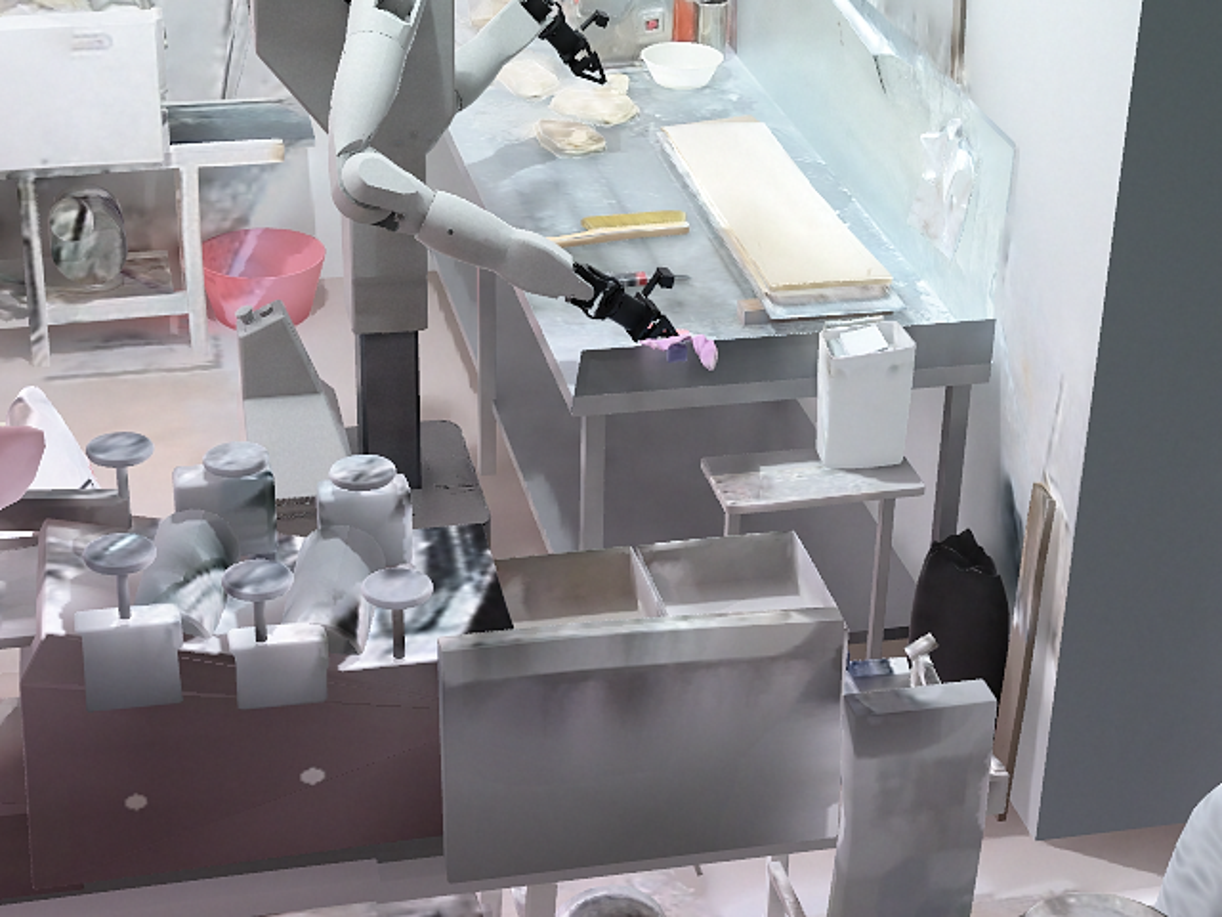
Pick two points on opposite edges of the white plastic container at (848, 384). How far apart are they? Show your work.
Actual size ≈ 16.8 cm
Edges: (817, 394), (910, 394)
Size in pixels = 910 − 817 = 93 px
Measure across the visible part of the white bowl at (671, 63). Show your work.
Actual size ≈ 16.8 cm
Edges: (647, 65), (717, 65)
Size in pixels = 717 − 647 = 70 px
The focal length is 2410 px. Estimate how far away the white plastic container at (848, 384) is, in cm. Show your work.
Distance = focal length × actual size ÷ size in pixels = 2410 × 16.8 ÷ 93 = 435.4 cm
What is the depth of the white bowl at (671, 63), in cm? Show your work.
Distance = focal length × actual size ÷ size in pixels = 2410 × 16.8 ÷ 70 = 578.4 cm
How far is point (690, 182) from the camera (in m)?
5.17
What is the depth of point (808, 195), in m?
5.09
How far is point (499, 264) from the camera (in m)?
4.30
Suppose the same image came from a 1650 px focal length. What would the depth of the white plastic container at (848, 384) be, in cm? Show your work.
Distance = focal length × actual size ÷ size in pixels = 1650 × 16.8 ÷ 93 = 298.1 cm
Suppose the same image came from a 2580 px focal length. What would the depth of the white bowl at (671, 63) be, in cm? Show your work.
Distance = focal length × actual size ÷ size in pixels = 2580 × 16.8 ÷ 70 = 619.2 cm
